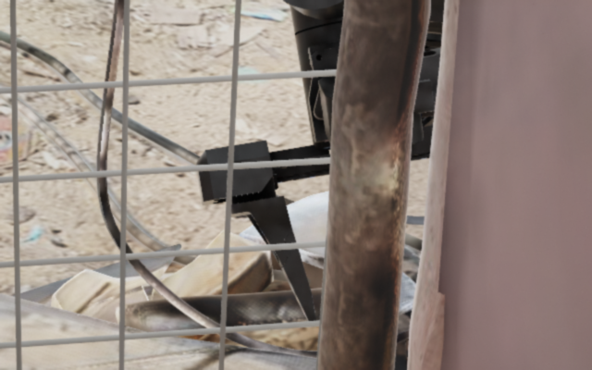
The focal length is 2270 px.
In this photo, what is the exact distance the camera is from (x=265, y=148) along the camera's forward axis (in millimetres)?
1210

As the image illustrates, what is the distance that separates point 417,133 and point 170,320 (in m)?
0.284

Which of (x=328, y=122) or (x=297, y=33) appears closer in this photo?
(x=328, y=122)

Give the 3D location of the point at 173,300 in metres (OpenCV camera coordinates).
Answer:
(-0.072, 0.068, 1.340)

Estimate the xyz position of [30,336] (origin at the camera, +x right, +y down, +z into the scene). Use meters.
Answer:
(-0.161, 0.092, 1.380)

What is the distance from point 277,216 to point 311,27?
4.10 inches

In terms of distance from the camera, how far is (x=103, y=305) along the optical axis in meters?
1.430

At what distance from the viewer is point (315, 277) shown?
4.913 feet

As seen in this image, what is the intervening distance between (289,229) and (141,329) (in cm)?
20.5

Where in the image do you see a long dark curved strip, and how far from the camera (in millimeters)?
[149,277], 1325 millimeters

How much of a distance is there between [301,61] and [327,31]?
0.028m

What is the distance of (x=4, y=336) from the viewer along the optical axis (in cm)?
137.9

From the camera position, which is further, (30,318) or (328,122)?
(30,318)

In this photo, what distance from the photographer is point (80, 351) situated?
1372 mm

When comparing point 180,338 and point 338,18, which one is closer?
point 338,18

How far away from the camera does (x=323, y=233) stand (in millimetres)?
1502

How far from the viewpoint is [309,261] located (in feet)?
4.876

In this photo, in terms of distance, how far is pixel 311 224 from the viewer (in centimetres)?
151.1
